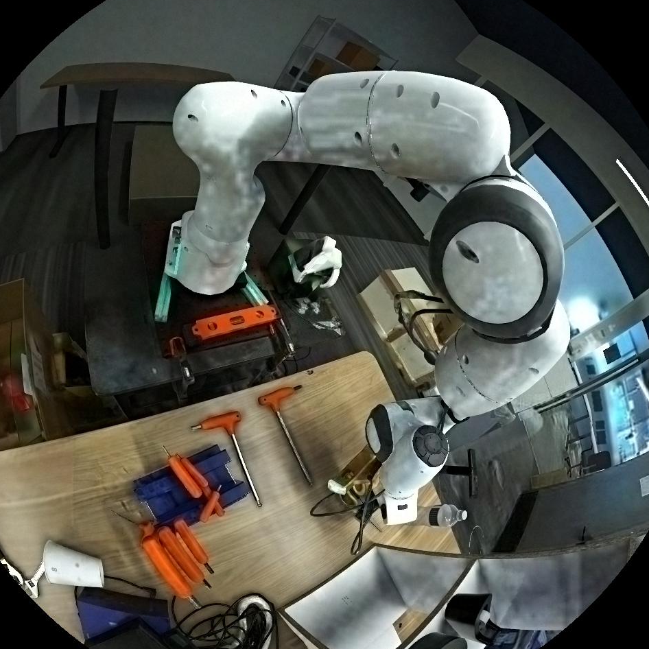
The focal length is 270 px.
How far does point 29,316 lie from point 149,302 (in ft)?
1.925

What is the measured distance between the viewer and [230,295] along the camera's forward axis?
0.586 metres

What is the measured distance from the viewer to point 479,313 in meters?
0.157

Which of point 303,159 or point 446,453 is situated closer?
point 303,159

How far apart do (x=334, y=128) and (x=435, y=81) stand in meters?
0.098

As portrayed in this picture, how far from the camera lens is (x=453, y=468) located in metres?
1.016

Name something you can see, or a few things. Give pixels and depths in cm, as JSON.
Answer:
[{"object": "tangled black cables", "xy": [266, 616], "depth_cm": 31.4}, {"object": "orange slab", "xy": [241, 321], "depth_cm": 54.0}]

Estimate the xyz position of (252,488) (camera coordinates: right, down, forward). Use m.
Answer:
(-0.148, 0.342, 0.473)

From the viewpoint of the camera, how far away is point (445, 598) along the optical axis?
9.57 inches

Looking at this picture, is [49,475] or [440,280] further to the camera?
[49,475]

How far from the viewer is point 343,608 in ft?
1.266

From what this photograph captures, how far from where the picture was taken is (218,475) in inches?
18.11

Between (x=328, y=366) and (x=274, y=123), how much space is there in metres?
0.614

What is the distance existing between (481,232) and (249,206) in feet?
1.099

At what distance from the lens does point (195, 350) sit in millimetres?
482

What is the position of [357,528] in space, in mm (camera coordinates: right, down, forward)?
(88, 516, 542)

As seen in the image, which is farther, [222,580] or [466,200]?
[222,580]

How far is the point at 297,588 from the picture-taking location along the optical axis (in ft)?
1.289
